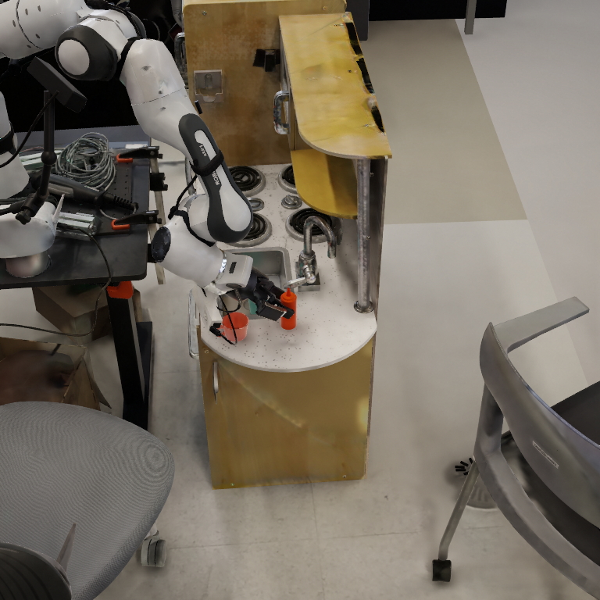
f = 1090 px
1. the gray chair at <566, 502> or the coiled gray cable at <81, 139> nearer to camera
Answer in a sentence.
For the gray chair at <566, 502> versus the coiled gray cable at <81, 139>, closer to the camera is the gray chair.
2. What's the distance from my viewpoint to the spot at <326, 480>? Answer in a sentence.
In camera coordinates, the spot at <326, 480> has a depth of 2.76 meters.
3. When you look at this picture and think about how far things are from the camera, which would you say is nearer, the spot at <326, 188> or the spot at <383, 447>? Answer in a sentence.
Looking at the spot at <326, 188> and the spot at <383, 447>, the camera sits closer to the spot at <326, 188>.
4. What distance separates the spot at <230, 313> from the camera? Answer in a sentence.
Along the camera's viewing axis, the spot at <230, 313> is 2.35 meters out.
5. Range to the spot at <42, 491>? Answer in a sentence.
Measured from the camera, the spot at <42, 491> is 2.13 meters away.
6. Depth estimate for the spot at <383, 246>, please. Answer in a sentence.
From where the picture was taken, the spot at <383, 246> is about 3.50 meters away.
7. What distance is there between the gray chair at <566, 502> and the coiled gray cable at <81, 139>? Answer in a sentence.
The distance of the gray chair at <566, 502> from the coiled gray cable at <81, 139> is about 1.36 meters.
8. Estimate how far from the lens the spot at <544, 344> is. Answer in a sentence.
The camera sees the spot at <544, 344> at a depth of 3.15 meters.
